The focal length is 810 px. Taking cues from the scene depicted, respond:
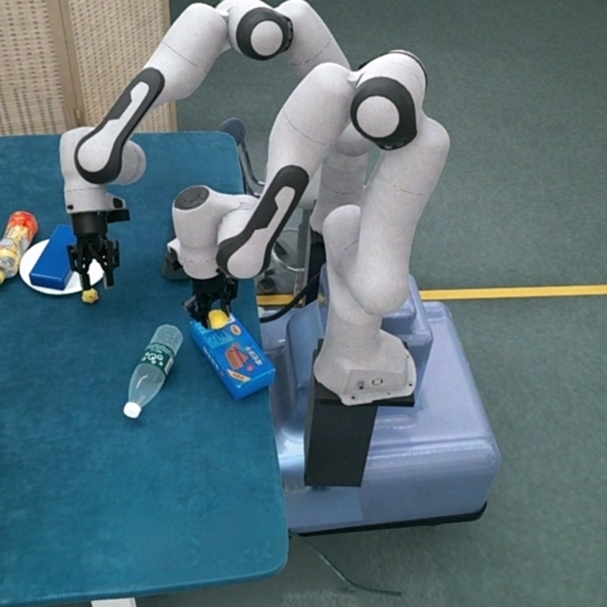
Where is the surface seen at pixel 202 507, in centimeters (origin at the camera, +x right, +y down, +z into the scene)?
(-19.1, 38.7, 153.7)

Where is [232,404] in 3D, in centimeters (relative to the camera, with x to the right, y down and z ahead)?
(-15.1, 21.3, 170.9)

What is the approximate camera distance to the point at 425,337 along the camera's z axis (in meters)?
1.948

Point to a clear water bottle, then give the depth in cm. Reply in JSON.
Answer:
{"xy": [167, 345], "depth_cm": 173.3}

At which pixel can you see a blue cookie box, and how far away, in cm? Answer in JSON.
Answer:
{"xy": [238, 375], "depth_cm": 170.3}

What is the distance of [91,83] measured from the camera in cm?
248.7

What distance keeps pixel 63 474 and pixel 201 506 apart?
0.909ft

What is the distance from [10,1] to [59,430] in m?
1.240

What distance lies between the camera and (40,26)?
2.260 m

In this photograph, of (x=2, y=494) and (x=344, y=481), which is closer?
(x=2, y=494)

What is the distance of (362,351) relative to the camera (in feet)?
5.422

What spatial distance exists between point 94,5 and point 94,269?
35.06 inches

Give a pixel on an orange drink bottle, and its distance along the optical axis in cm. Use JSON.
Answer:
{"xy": [18, 235], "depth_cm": 194.8}

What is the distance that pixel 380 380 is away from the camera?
1.715 meters

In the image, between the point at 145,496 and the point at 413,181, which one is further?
the point at 145,496

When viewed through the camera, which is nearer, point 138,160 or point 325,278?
point 138,160

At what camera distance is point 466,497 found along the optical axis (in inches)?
85.18

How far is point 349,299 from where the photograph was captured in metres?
1.591

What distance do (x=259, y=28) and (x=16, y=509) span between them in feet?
3.377

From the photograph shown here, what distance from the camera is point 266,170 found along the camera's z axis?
2.633 metres
